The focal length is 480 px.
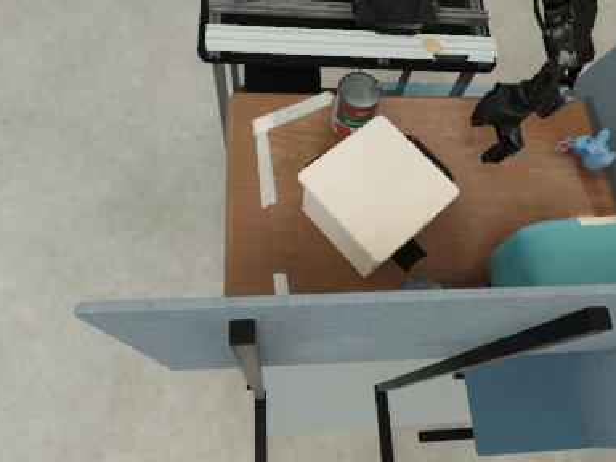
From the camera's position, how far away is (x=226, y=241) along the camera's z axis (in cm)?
65.8

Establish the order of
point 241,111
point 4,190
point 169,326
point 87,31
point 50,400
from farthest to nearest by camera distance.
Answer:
point 87,31
point 4,190
point 50,400
point 241,111
point 169,326

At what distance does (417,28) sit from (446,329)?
0.532 metres

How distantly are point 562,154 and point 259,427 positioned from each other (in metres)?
0.894

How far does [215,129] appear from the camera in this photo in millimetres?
1487

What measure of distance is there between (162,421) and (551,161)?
102.3cm

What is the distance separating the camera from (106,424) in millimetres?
1159

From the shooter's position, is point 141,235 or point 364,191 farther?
point 141,235

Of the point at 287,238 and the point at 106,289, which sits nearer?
the point at 287,238

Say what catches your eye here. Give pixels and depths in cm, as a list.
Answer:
- cream box (372, 210): 57.7 cm
- blue elephant (594, 159): 71.4 cm

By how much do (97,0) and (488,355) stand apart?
1686 millimetres

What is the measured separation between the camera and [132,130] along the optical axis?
57.60 inches

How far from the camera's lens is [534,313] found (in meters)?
0.427

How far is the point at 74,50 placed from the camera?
1556mm

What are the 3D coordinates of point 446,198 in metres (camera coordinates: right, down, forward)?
(0.173, -0.041, 0.591)

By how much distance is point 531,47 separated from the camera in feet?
5.640

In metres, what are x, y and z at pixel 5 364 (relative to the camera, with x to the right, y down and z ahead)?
(-0.737, 0.327, 1.193)

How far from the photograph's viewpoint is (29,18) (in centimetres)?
159.0
